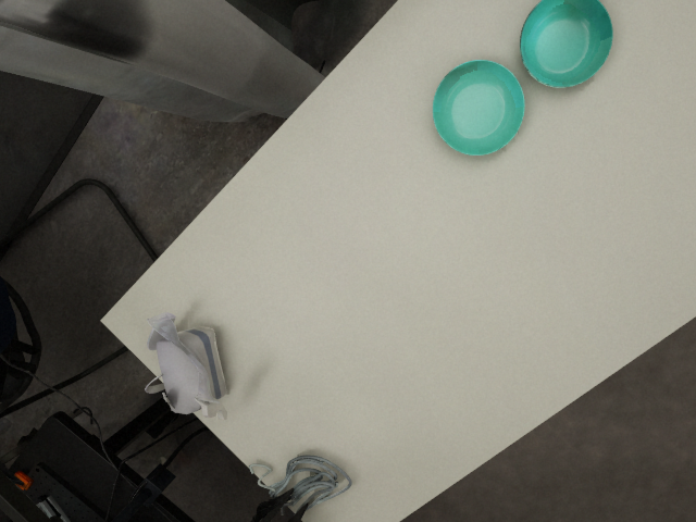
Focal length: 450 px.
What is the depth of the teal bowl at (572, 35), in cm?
67.7
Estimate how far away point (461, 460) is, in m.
0.933
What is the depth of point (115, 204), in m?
1.678
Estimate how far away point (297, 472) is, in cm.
95.1
